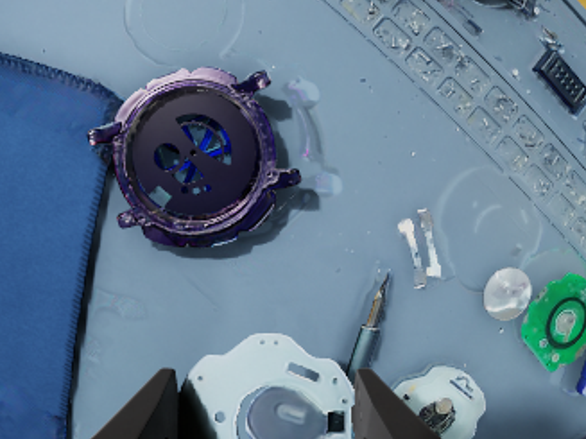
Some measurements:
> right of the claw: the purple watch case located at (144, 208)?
no
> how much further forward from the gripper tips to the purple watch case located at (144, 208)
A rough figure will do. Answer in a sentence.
The remaining forward travel before the fingers are even with the purple watch case located at (144, 208) is 6 cm.
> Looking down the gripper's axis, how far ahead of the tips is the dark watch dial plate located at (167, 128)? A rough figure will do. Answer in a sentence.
Moving straight along its axis, the tool tip reaches the level of the dark watch dial plate located at (167, 128) after 7 cm.
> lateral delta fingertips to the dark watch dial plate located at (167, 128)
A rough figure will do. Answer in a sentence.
The left/right gap between the gripper fingers and the dark watch dial plate located at (167, 128) measures 3 cm to the left.
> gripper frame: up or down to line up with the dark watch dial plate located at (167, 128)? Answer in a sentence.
To aim directly at the dark watch dial plate located at (167, 128), the end effector must shift, in its own frame, up.
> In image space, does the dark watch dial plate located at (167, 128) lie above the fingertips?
Yes.
